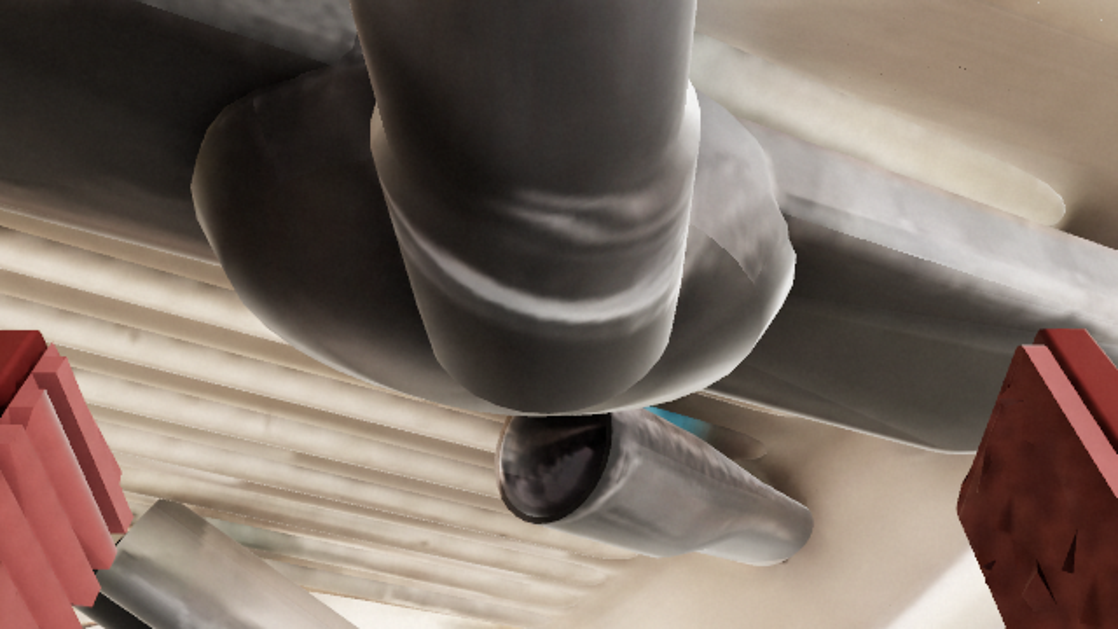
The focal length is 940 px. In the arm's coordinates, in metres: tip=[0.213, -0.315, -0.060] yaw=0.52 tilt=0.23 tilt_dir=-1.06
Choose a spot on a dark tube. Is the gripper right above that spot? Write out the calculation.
Dark tube: at (605, 479)
Where the gripper would land: (543, 255)
Error right in the image ≈ 0.011 m
Error up in the image ≈ -0.101 m
Image right, in the arm's axes = (cos(yaw), sin(yaw)) = (cos(0.52), sin(0.52)) = (0.868, 0.497)
Image up, in the arm's axes = (-sin(yaw), cos(yaw)) = (-0.497, 0.868)
Move = error right × image right + error up × image up = 0.011 × (0.868, 0.497) + (-0.101) × (-0.497, 0.868) = (0.060, -0.082) m
Goal = tip + move = (0.213, -0.315) + (0.060, -0.082) = (0.273, -0.397) m
Distance to move = √(0.060² + (-0.082)²) = 0.102 m
Lined up (within 0.02 m)? 0.102 ≥ 0.02, so no
